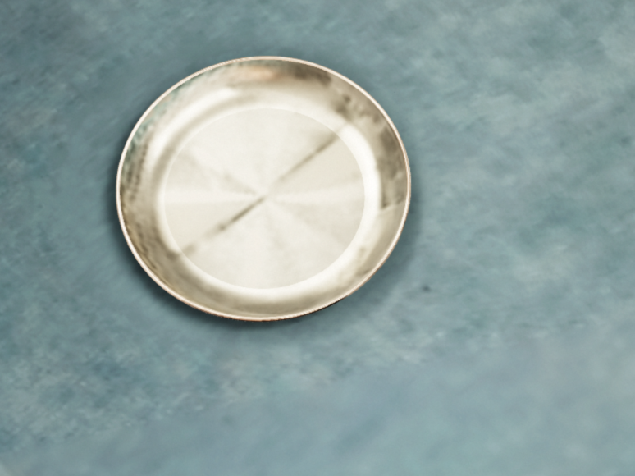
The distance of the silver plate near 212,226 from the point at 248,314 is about 0.05 metres.
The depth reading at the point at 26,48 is 1.62 metres.
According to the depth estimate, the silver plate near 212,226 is 1.58 metres from the camera.
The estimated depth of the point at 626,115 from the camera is 1.60 metres.
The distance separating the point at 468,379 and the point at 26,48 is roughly 0.27 metres.
